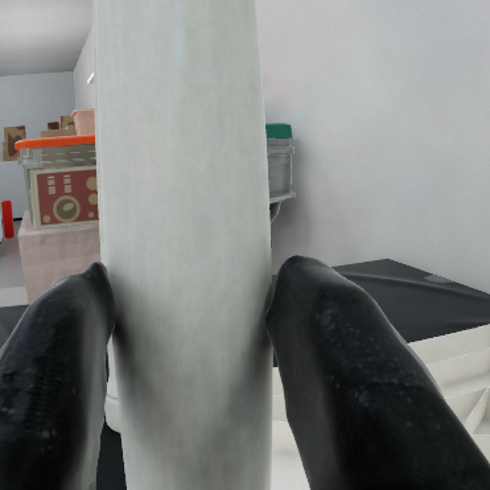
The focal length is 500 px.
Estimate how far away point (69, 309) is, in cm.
7.3
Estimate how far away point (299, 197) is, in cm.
153.8
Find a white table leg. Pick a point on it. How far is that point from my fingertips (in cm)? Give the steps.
Where the fingertips would meet: at (190, 273), depth ≈ 10.2 cm
White table leg: at (194, 486), depth ≈ 9.5 cm
Forward = object depth - fingertip depth = 9.5 - 10.2 = -0.7 cm
Right of the fingertips ≈ 0.1 cm
Down from the fingertips ≈ 4.4 cm
Total distance = √(forward² + right² + down²) = √((-0.7)² + 0.1² + 4.4²) = 4.5 cm
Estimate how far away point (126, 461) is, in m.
0.106
